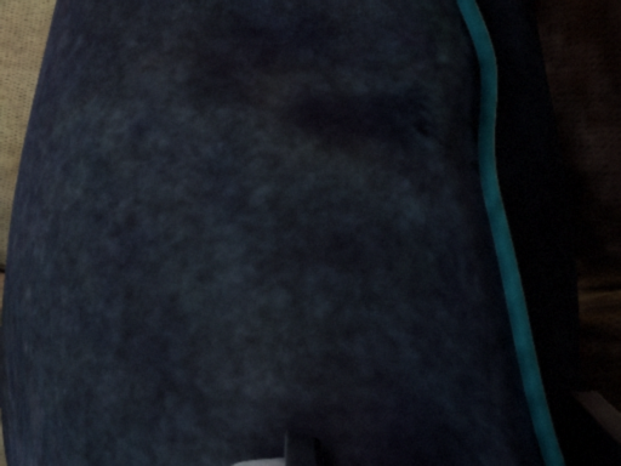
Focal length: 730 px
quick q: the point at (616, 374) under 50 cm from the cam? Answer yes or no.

Yes

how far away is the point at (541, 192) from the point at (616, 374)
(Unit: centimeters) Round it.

~8 cm

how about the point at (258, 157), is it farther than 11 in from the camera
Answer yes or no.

No

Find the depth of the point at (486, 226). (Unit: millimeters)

~155 mm

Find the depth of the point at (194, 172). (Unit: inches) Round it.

~6 in

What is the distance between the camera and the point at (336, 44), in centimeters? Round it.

~17 cm

